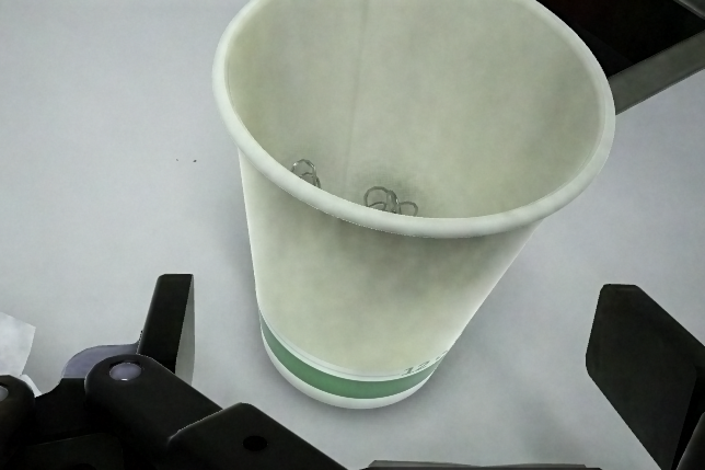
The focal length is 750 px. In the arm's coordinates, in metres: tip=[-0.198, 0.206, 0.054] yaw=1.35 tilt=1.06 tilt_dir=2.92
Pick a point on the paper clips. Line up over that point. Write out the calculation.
Paper clips: at (397, 210)
Going straight down, the gripper lands at: (367, 350)
Offset right in the picture ≈ 0.016 m
Offset up in the picture ≈ 0.054 m
Picture right, in the arm's axes = (cos(yaw), sin(yaw)) = (cos(1.35), sin(1.35)) = (0.219, 0.976)
Picture up, in the arm's axes = (-sin(yaw), cos(yaw)) = (-0.976, 0.219)
Move = offset right × picture right + offset up × picture up = 0.016 × (0.219, 0.976) + 0.054 × (-0.976, 0.219) = (-0.049, 0.027) m
Target = tip + move = (-0.198, 0.206) + (-0.049, 0.027) = (-0.247, 0.233) m
Length of the move = √((-0.049)² + 0.027²) = 0.056 m
Lined up before moving (within 0.02 m)? 0.056 ≥ 0.02, so no
